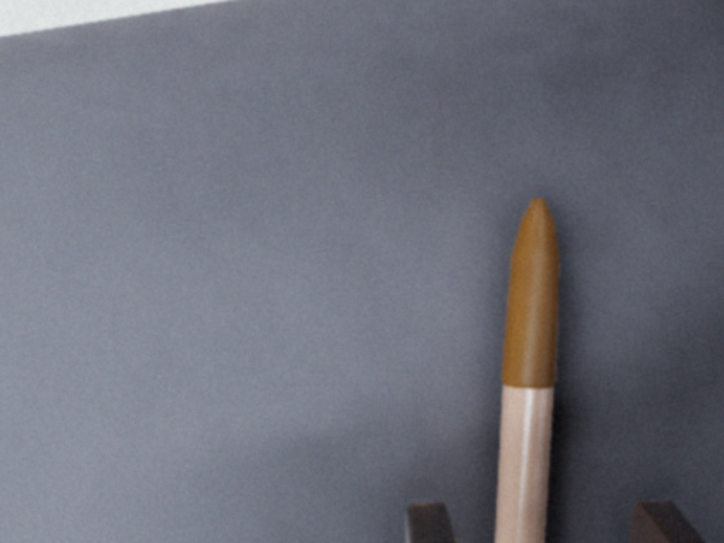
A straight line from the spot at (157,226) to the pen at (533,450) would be 0.082 metres long.
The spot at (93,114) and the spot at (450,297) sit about 0.075 metres from each other.
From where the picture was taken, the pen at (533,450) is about 0.175 metres away.
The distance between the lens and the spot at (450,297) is 0.184 metres.
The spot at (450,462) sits 0.185 metres from the camera.
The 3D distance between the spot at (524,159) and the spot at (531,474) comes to 0.059 metres.
